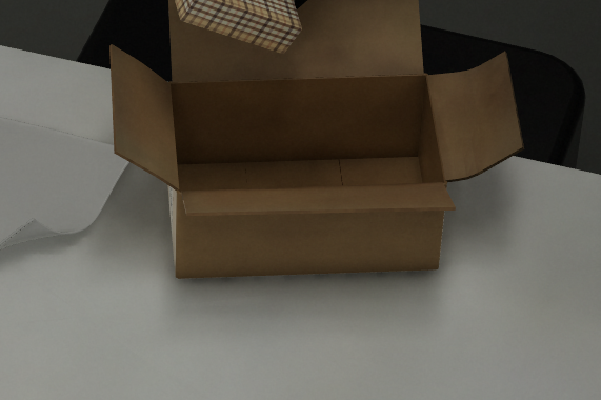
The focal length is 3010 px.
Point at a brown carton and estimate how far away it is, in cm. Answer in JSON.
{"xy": [235, 132], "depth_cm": 257.2}
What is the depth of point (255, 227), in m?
2.466
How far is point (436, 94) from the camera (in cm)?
251.3
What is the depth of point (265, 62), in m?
2.535
